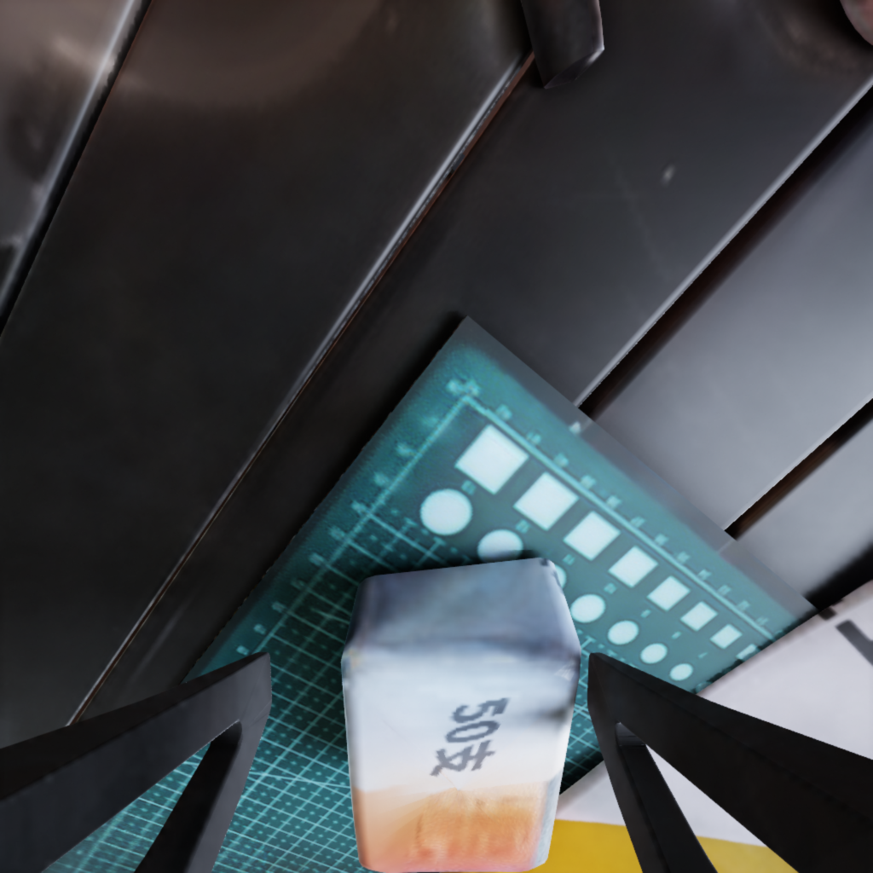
Relative to the gripper, the surface at (767, 349) is on the right.
The fingertips would draw level with the surface at (599, 563) after a forward move of 0.018 metres.
Per the wrist feed, pointing the jaws at the surface at (767, 349) needs a move up.
Projected onto the approach axis, the distance from the fingertips to the surface at (740, 687) comes to 0.028 metres.
To line the gripper up with the surface at (599, 563), it needs to move 0.047 metres right.
In the tool frame, the up-or-down offset from the tool line to the surface at (599, 563) is 0.021 metres up.
In the tool frame, the up-or-down offset from the tool line to the surface at (740, 687) is 0.024 metres down.
